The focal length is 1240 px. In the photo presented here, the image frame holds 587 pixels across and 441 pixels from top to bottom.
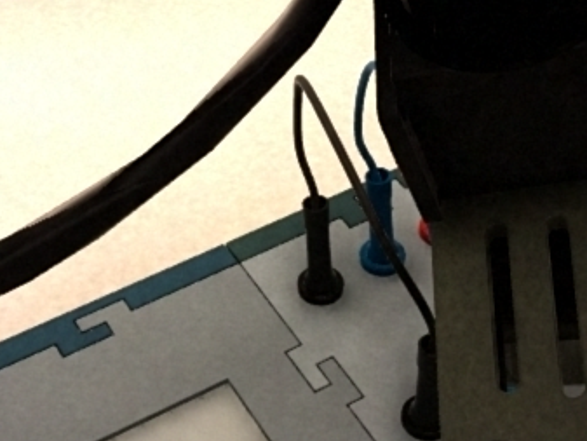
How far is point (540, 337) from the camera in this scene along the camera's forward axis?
0.21 m

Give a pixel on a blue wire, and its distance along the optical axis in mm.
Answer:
(359,110), 341 mm

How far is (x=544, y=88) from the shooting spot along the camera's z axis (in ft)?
0.65

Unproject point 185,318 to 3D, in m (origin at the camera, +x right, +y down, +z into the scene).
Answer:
(-0.032, 0.029, 0.370)

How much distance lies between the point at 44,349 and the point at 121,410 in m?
0.03

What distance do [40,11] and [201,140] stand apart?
18.62 inches

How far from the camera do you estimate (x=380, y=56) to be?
0.20 m

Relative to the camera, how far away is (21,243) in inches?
5.50

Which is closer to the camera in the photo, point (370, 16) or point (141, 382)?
point (141, 382)

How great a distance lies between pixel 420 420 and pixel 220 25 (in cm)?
30.6

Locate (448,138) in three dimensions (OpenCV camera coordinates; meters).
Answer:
(0.026, -0.014, 0.209)

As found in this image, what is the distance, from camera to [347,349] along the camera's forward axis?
36.2cm

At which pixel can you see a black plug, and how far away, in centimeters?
(317, 227), 35.6 centimeters

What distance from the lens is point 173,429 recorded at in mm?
346

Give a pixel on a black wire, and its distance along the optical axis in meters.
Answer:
(328, 126), 0.302 meters

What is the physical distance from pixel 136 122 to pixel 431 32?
36.7cm

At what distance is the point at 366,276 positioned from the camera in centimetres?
38.1

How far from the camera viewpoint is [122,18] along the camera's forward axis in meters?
0.60
